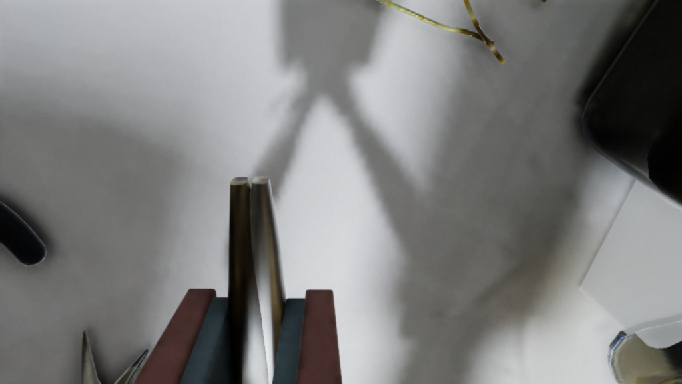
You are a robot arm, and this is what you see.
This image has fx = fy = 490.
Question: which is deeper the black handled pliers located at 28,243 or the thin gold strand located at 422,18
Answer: black handled pliers

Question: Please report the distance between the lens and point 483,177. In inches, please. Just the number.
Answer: 5.4

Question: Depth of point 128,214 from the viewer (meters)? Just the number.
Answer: 0.143

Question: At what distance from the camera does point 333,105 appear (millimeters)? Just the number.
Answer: 129

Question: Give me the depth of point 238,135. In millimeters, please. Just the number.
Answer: 133

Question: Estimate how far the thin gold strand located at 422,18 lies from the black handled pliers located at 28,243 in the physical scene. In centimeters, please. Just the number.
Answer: 12.4

